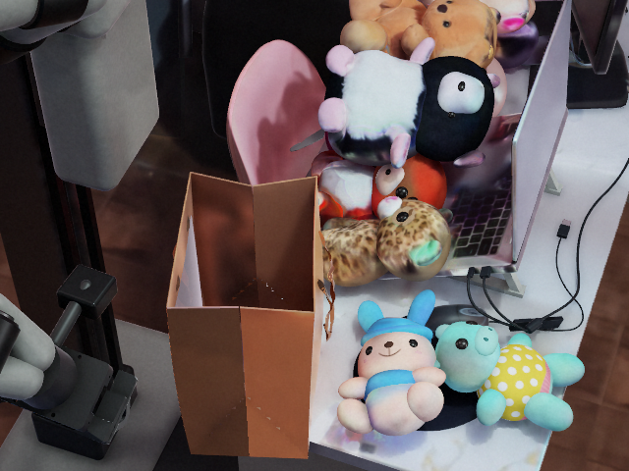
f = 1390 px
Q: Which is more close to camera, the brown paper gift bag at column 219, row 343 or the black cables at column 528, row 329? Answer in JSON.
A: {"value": "brown paper gift bag"}
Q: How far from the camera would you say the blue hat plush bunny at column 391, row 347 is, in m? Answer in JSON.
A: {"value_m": 1.78}
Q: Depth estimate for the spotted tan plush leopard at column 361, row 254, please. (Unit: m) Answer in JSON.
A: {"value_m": 1.89}
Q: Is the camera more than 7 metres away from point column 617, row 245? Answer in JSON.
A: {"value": false}
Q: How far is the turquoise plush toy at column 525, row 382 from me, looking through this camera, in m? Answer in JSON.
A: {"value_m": 1.77}
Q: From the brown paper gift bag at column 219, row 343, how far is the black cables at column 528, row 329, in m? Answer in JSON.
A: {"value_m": 0.46}
